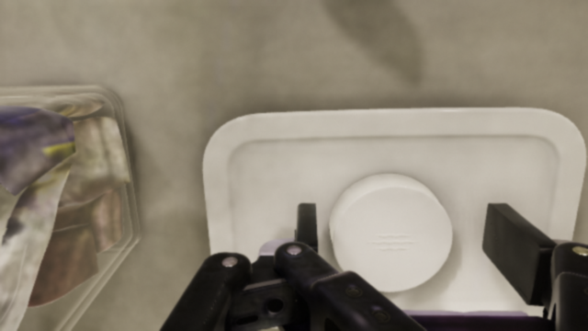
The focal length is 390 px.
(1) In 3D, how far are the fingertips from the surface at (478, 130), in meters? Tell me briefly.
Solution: Something like 0.048 meters.
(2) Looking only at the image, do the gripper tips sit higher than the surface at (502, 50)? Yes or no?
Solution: No.
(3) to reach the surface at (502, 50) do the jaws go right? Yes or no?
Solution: yes
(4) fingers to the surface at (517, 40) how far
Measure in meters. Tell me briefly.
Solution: Estimated at 0.099 meters.
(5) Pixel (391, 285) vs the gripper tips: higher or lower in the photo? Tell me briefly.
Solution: In the photo, pixel (391, 285) appears lower than the gripper tips.
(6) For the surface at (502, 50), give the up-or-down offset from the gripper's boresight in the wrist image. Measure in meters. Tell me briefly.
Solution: Roughly 0.067 meters up.
